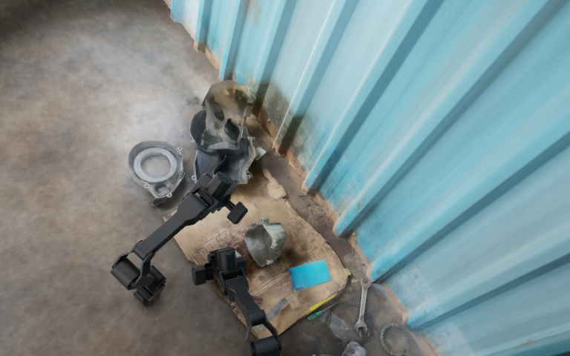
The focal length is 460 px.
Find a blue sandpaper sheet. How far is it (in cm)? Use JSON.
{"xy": [305, 274], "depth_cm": 174.5}
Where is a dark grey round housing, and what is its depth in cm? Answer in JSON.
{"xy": [162, 147], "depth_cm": 188.0}
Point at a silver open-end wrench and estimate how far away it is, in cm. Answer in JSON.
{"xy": [367, 285], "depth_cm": 179.1}
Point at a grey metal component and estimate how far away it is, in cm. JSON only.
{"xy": [272, 236], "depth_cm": 162.1}
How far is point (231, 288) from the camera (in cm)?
137.2
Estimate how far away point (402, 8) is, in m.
1.211
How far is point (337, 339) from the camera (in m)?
1.669
